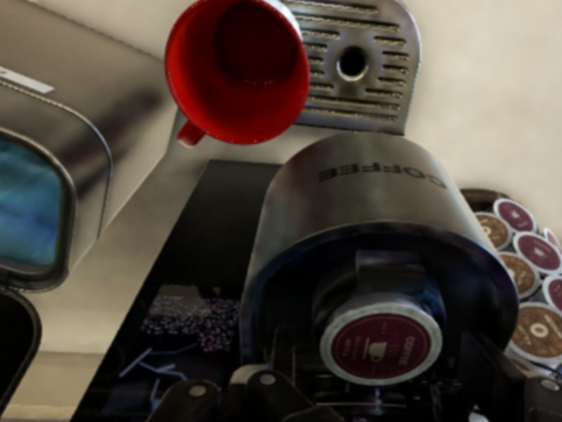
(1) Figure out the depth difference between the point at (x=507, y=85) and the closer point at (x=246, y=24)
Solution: 5.2 cm.
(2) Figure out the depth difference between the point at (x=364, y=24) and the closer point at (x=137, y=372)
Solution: 12.2 cm.
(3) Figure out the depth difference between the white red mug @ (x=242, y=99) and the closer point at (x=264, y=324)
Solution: 14.1 cm.
